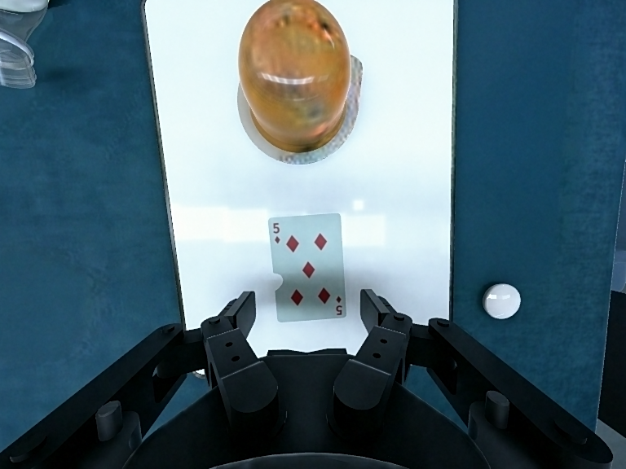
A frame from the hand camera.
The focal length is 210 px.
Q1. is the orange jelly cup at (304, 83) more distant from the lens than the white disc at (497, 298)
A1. nope

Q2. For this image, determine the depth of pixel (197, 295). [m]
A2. 0.168

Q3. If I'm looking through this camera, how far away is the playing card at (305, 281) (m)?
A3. 0.168

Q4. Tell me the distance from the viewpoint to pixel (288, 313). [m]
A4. 0.170

